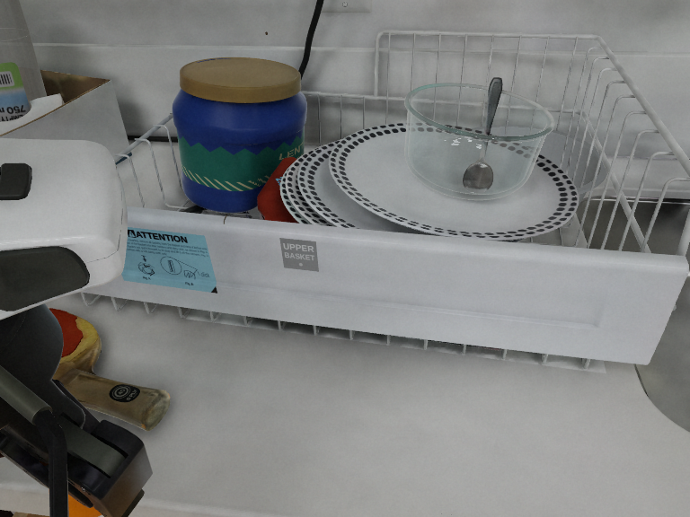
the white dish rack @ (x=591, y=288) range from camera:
40.4 cm
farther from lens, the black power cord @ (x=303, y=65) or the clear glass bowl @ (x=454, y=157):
the black power cord
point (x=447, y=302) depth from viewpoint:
44.1 cm
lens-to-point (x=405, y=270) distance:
43.0 cm
